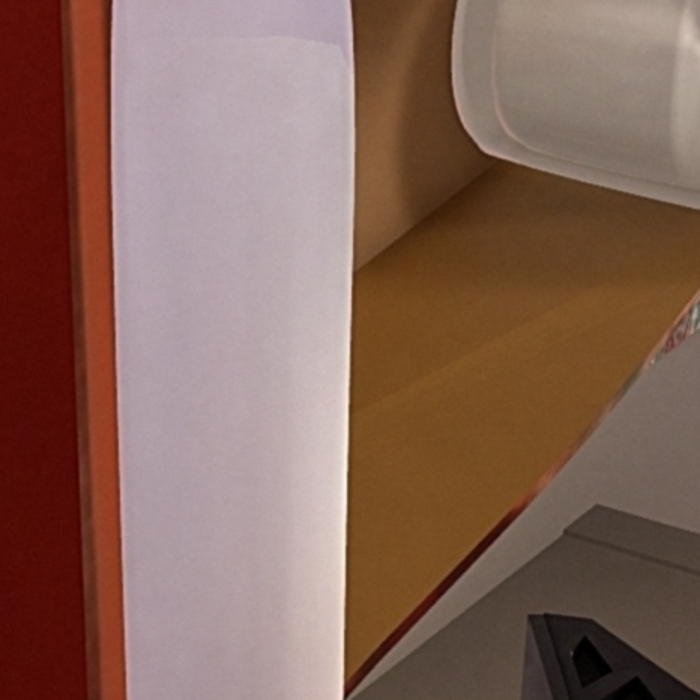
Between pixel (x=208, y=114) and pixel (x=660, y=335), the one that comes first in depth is pixel (x=208, y=114).
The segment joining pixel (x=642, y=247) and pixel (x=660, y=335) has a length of 1.6 inches.
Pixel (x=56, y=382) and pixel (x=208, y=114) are 2.5 inches apart.
